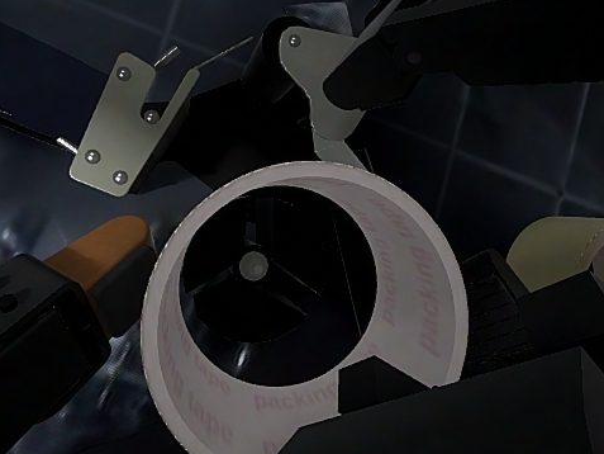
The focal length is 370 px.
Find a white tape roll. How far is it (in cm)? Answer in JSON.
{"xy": [250, 414], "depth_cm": 11.7}
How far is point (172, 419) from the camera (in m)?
0.088
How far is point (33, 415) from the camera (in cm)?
9.1
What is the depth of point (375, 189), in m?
0.094
